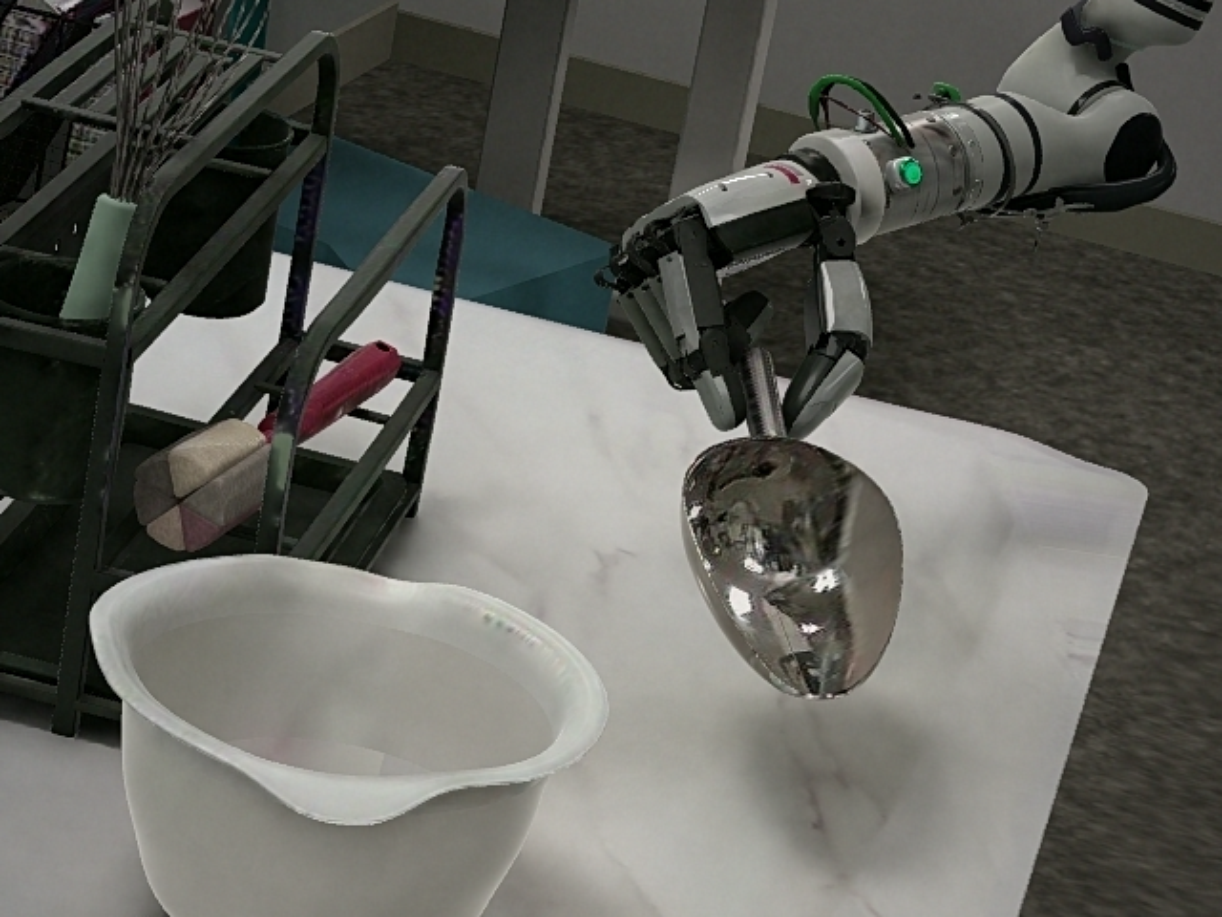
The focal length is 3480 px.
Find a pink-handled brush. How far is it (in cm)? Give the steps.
Position in the image: (199, 469)
Opposite edges: (189, 433), (242, 521)
Size in pixels = sqrt((242 - 189)**2 + (521 - 433)**2) = 103 px
Real size ~ 4.8 cm
Distance from the camera = focal length * real size / size in pixels = 3480 * 4.8 / 103 = 162.2 cm
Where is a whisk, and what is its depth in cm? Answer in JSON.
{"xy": [90, 264], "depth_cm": 156.4}
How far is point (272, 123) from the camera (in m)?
1.813
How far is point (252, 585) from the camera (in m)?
1.482
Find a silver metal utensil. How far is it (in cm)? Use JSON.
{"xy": [800, 593], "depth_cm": 166.6}
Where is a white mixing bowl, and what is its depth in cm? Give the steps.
Position in the image: (430, 698)
Opposite edges: (122, 735), (601, 735)
Size in pixels = 601 - 122 = 479 px
Real size ~ 19.0 cm
Distance from the camera = focal length * real size / size in pixels = 3480 * 19.0 / 479 = 138.0 cm
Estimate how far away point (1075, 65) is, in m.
1.909
